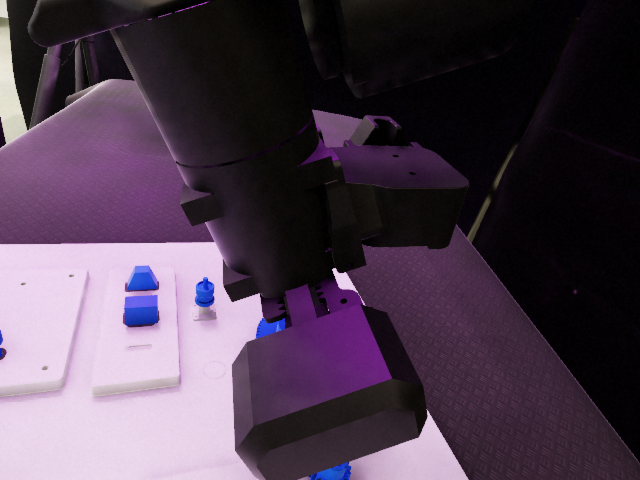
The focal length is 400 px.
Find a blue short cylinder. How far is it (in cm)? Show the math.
Location: (208, 292)
Endpoints: (205, 277), (205, 307)
Size in pixels = 307 - 277 = 30 px
Real size ≈ 2.4 cm
Depth = focal length * real size / size in pixels = 400 * 2.4 / 30 = 32.0 cm
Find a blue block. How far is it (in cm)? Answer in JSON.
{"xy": [149, 281], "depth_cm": 31.2}
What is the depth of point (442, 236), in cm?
17.9
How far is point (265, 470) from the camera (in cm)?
12.4
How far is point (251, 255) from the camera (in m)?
0.161
